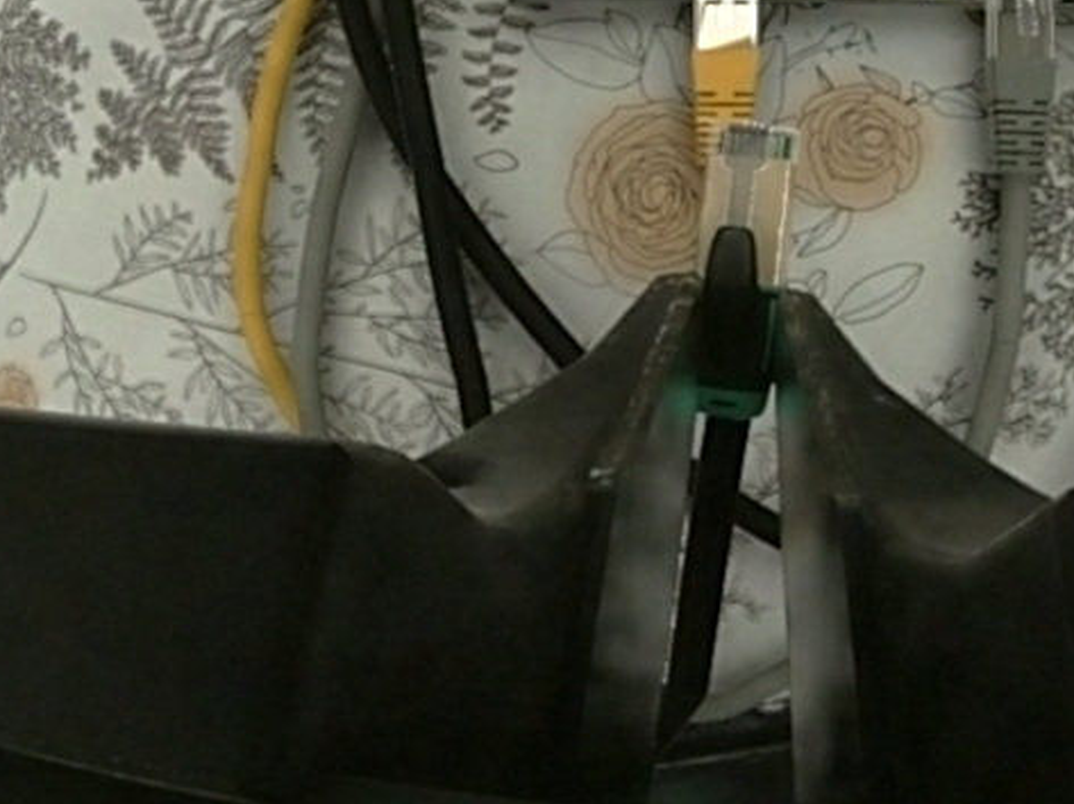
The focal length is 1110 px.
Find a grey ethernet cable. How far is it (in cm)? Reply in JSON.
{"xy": [312, 391], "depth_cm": 22.1}
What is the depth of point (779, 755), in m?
0.24
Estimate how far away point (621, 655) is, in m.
0.09
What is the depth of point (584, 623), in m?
0.07
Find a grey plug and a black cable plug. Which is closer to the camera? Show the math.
Grey plug: at (1011, 39), depth ~ 20.5 cm
Black cable plug: at (739, 221), depth ~ 14.4 cm
Compare the depths: 14.4 < 20.5
Closer to the camera: black cable plug
